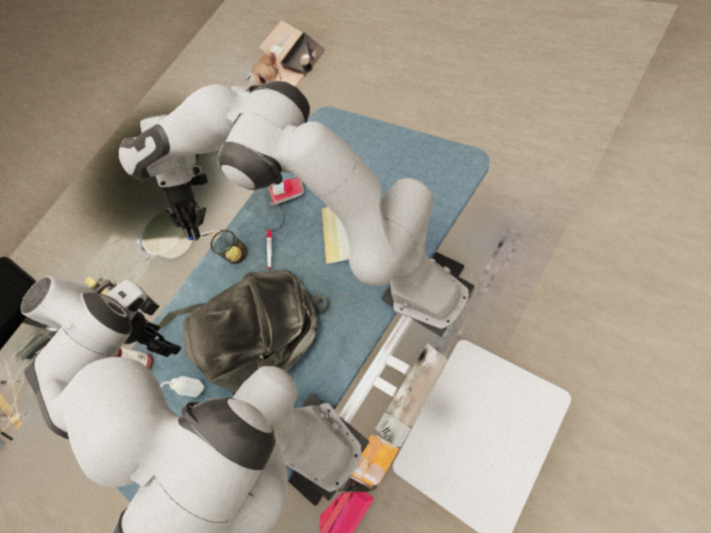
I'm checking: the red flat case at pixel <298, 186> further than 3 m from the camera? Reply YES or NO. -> NO
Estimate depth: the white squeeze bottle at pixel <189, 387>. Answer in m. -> 1.20 m
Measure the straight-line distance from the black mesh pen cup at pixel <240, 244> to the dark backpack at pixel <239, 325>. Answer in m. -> 0.30 m
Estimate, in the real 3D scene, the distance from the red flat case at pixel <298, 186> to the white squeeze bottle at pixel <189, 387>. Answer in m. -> 0.74 m
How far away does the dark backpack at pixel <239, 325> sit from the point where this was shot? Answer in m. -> 1.24 m
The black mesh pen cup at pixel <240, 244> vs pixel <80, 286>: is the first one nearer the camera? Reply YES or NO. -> NO
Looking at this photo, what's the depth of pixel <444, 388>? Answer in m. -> 1.60 m
